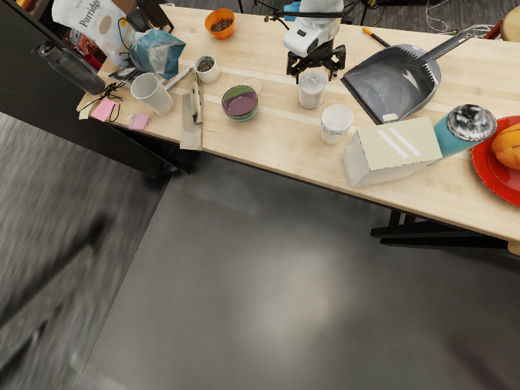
Question: For a 15 cm opening, is the white cup at (158, 97) narrow enough?
Answer: Yes

Question: How far away does the lidded box at (400, 140) sit from the point where this was shot? Report lengths in centimeters. Tell me briefly.
Answer: Measured from the camera, the lidded box at (400, 140) is 48.9 cm away.

Question: what is distance of the white cup at (158, 97) to the camera
Report lengths in centimeters. Tell me briefly.
Answer: Looking through the camera, the white cup at (158, 97) is about 73.9 cm away.

